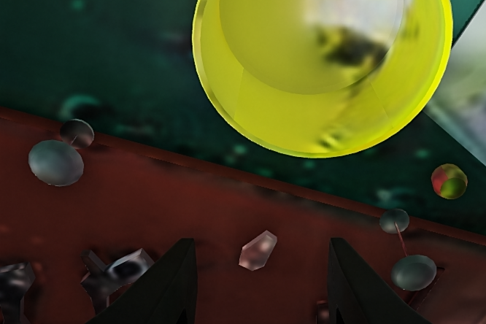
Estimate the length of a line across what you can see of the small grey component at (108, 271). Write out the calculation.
Physical size: about 1.2 cm
Edge pixels: (89, 249), (122, 286)
Size in pixels = sqrt((122 - 89)^2 + (286 - 249)^2) = 50 px
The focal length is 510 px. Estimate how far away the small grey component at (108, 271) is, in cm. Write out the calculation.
Distance = focal length * physical size / size in pixels = 510 * 1.2 / 50 = 12.2 cm
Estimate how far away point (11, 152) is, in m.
0.110
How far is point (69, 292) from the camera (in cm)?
12.8
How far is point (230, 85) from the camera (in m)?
0.092
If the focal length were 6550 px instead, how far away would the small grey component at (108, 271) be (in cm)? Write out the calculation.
Distance = focal length * physical size / size in pixels = 6550 * 1.2 / 50 = 157.2 cm
